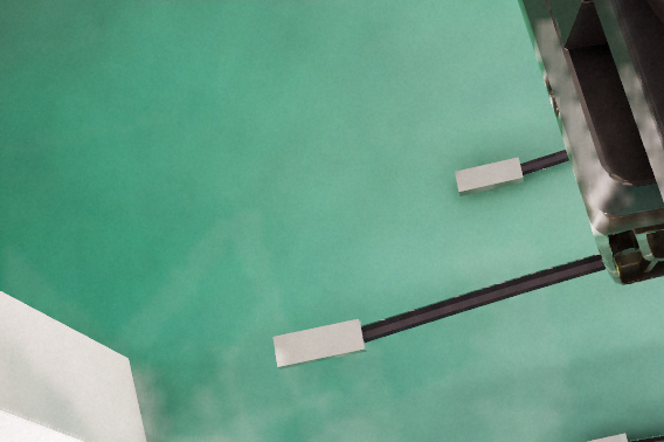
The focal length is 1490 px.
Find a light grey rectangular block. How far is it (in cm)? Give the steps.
Location: (310, 347)
Edges: (275, 355), (569, 280)
Size in pixels = sqrt((569 - 275)^2 + (355 - 280)^2) = 303 px
Real size ≈ 5.6 cm
Depth = focal length * real size / size in pixels = 1490 * 5.6 / 303 = 27.5 cm
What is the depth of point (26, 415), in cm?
27.8
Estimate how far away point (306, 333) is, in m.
0.278
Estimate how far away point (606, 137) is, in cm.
19.3
